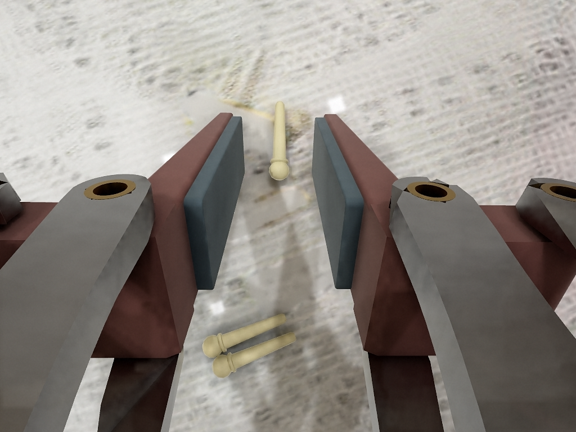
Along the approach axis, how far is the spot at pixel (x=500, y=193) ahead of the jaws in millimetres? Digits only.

7

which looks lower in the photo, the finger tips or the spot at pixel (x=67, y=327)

The spot at pixel (x=67, y=327).

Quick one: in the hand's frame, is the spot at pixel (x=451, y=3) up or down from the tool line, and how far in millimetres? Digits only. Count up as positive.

43

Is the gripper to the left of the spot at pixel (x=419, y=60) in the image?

Yep.

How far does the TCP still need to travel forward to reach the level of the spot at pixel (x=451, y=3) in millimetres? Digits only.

51

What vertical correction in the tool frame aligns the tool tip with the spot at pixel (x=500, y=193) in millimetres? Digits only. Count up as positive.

-21

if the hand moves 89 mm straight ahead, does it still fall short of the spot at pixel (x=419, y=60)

Nope.

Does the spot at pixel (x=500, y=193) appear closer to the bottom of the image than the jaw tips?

Yep.

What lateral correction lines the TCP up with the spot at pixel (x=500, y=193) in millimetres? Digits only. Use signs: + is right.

85

